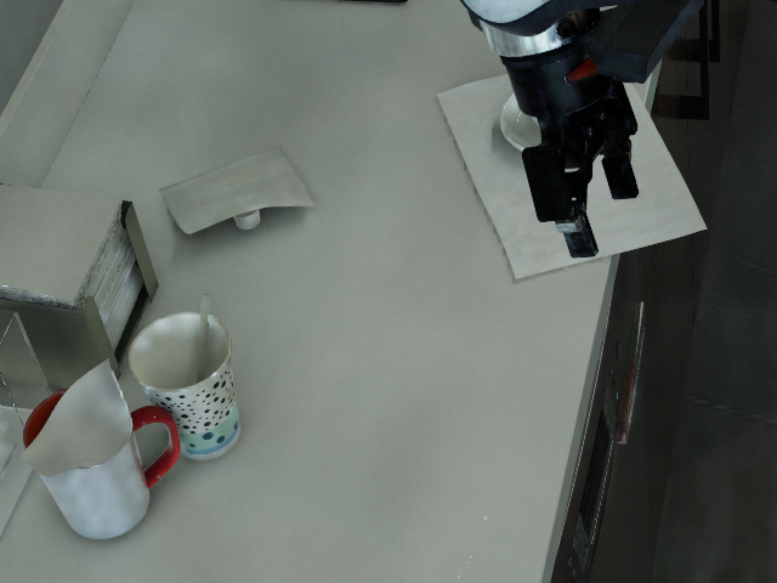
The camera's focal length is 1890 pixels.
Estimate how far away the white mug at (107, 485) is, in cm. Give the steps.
Actual span ≈ 11.6 cm
Endpoints: (64, 515), (179, 438)
Span in pixels = √((179 - 64)² + (515 - 438)²) = 138 px
Depth = focal length × actual span / span in pixels = 1890 × 11.6 / 138 = 158.9 cm
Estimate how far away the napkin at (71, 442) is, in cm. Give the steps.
Actual span ≈ 9.4 cm
Endpoints: (40, 474), (121, 392)
Span in pixels = √((121 - 40)² + (474 - 392)²) = 115 px
Depth = focal length × actual span / span in pixels = 1890 × 9.4 / 115 = 154.5 cm
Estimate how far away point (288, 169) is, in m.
1.889
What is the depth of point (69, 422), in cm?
156.3
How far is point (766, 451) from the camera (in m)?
2.644
